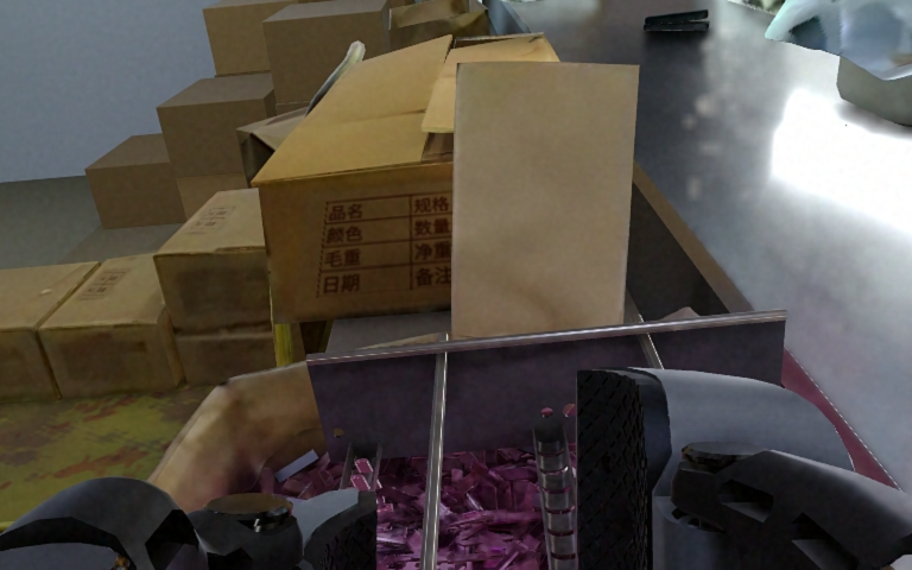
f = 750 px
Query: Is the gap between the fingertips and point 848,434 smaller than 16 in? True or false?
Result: true
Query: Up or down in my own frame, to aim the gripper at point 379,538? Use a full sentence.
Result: For pointing at point 379,538, the required vertical shift in gripper coordinates is down.
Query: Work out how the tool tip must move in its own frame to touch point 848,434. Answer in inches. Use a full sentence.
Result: The TCP reaches point 848,434 after a tool-frame translation of 6.8 in right, 0.9 in down and 8.6 in forward.
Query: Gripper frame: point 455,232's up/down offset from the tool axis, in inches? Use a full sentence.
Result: In the end effector frame, the vertical misalignment between the approach axis and point 455,232 is 3.0 in up.
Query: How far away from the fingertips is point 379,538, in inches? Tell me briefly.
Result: Distance from the fingertips to point 379,538: 8.1 in.
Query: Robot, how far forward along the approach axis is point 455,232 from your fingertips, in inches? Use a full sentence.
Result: Along where the gripper points, the separation between its tips and point 455,232 is 13.0 in.
